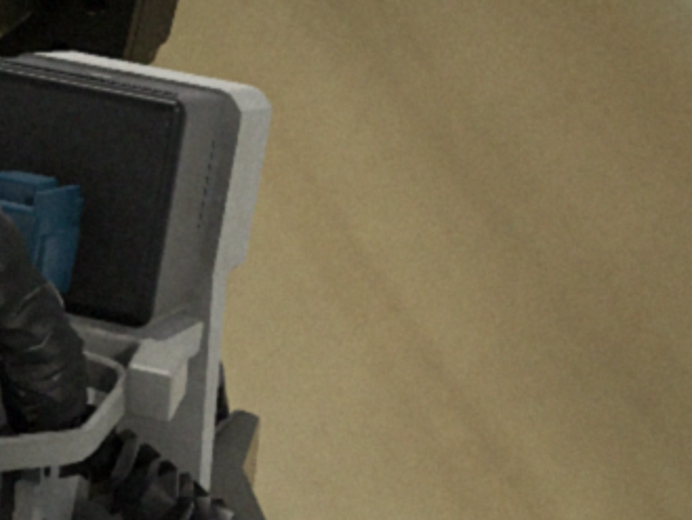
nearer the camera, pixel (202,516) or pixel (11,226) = Pixel (11,226).
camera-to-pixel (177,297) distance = 12.3 inches.
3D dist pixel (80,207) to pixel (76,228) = 0.1 inches.
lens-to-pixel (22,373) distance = 10.6 inches.
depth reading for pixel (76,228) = 11.7 inches.
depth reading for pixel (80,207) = 11.7 inches.
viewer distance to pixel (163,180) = 11.7 inches.
